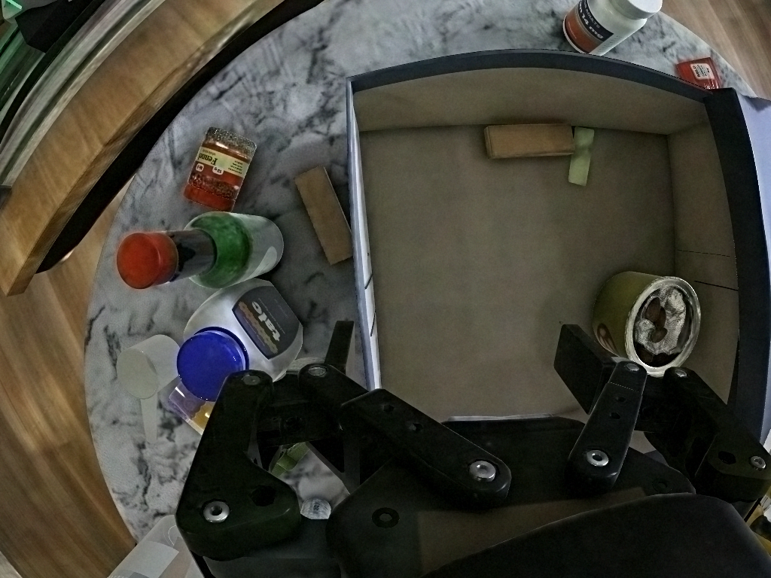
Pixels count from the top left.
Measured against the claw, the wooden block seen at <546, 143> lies right.
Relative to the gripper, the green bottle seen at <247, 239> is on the left.
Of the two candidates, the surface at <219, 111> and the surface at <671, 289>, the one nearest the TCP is the surface at <671, 289>.
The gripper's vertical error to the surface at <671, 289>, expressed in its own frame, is 1.7 centimetres down.
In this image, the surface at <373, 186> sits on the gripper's left.
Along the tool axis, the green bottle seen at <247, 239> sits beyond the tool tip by 7.0 centimetres.
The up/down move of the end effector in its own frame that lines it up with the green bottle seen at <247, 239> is 2.6 centimetres up.
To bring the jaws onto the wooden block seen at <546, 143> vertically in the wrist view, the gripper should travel 9.0 centimetres up.
